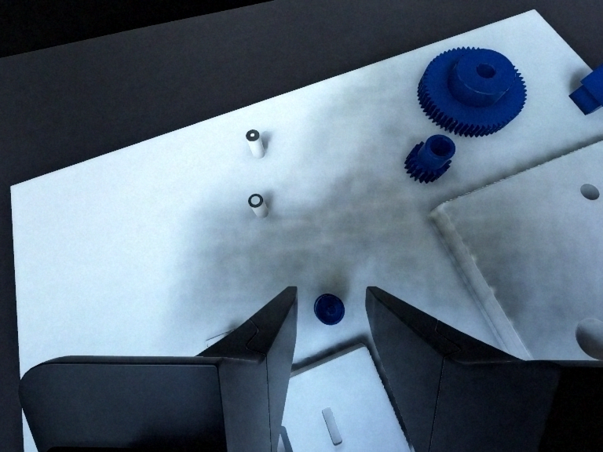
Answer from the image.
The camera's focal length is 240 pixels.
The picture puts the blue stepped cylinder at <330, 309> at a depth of 10.6 cm.
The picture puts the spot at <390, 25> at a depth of 18.9 cm.
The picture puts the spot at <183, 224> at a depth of 14.3 cm.
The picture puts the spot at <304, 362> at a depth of 12.1 cm.
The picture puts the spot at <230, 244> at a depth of 13.8 cm.
